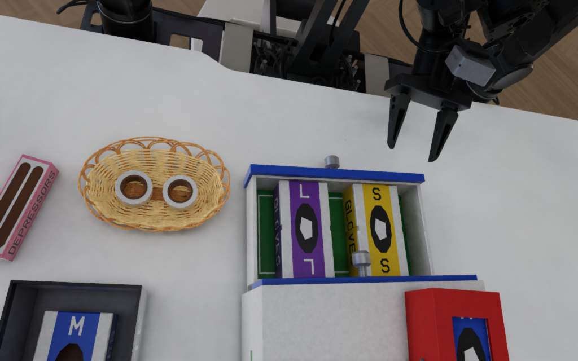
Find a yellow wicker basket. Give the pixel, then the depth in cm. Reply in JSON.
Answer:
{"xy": [136, 219], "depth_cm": 48.3}

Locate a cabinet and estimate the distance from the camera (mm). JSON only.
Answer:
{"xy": [327, 316], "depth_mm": 384}

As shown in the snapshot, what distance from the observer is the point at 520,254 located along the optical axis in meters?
0.646

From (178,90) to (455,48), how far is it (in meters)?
0.391

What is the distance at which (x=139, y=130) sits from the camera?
0.553m

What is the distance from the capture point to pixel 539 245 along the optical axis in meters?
0.663

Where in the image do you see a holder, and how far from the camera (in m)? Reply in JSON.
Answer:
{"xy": [433, 306], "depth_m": 0.361}

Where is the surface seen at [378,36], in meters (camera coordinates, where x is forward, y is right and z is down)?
(1.777, 0.414, -0.665)

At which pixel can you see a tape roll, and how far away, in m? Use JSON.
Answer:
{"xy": [126, 176], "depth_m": 0.481}

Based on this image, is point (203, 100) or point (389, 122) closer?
point (389, 122)

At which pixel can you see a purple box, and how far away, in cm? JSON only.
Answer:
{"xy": [303, 203], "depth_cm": 51.0}

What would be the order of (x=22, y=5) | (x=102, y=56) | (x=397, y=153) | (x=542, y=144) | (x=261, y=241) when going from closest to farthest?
1. (x=261, y=241)
2. (x=102, y=56)
3. (x=397, y=153)
4. (x=542, y=144)
5. (x=22, y=5)

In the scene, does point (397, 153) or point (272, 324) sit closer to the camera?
point (272, 324)

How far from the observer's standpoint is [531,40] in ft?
1.965

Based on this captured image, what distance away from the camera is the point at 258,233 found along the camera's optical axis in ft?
1.723

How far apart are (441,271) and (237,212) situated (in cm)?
32.9

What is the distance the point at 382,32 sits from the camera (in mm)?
1793

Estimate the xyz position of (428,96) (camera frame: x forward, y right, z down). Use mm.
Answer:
(508, 185, -112)

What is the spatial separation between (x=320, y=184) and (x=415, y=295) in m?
0.194

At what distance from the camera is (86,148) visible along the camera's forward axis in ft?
1.723

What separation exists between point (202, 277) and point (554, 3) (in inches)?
25.18

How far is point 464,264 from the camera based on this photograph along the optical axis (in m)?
0.613
